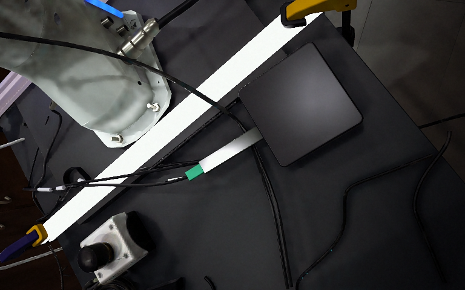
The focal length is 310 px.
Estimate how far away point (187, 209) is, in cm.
47.9
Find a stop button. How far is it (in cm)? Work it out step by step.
Position in the image: (103, 247)
Edges: (98, 227), (129, 268)
Size in the image = √((129 - 98)² + (268 - 227)²) = 51 px
Real size ≈ 7.7 cm
Distance from the camera = focal length × real size / size in the image = 310 × 7.7 / 51 = 46.8 cm
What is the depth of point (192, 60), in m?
0.451
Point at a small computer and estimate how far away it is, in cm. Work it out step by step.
Position in the image: (315, 113)
Edges: (259, 132), (338, 80)
Size in the image = √((338 - 259)² + (132 - 80)²) = 95 px
Real size ≈ 11.1 cm
Distance from the camera = focal length × real size / size in the image = 310 × 11.1 / 95 = 36.2 cm
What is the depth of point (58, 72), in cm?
38.1
